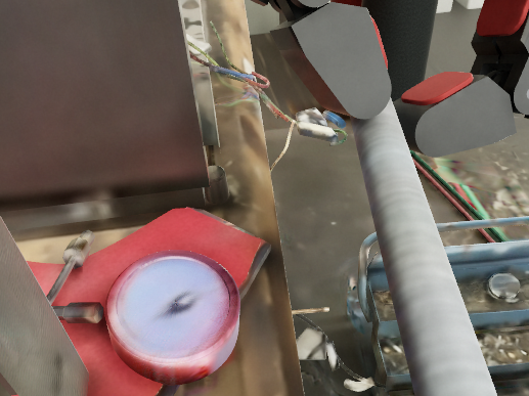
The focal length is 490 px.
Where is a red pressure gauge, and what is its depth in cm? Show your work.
Pixel: (152, 326)
Edge pixels: (172, 249), (172, 385)
Apparent size = 385 - 249 = 136 px
True size ~ 7.5 cm
Distance = focal length * true size / apparent size = 490 * 7.5 / 136 = 27.0 cm
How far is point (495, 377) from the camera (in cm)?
80.5
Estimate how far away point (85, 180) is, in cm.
33.8
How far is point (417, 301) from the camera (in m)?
0.16
